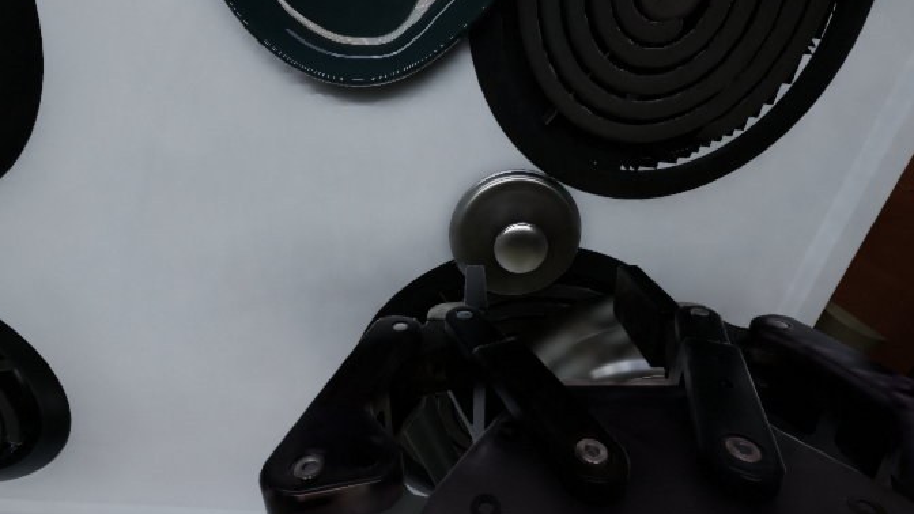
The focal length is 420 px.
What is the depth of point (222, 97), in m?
0.210
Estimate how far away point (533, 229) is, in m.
0.212
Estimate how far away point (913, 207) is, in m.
0.479
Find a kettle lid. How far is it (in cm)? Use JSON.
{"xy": [514, 242], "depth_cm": 21.3}
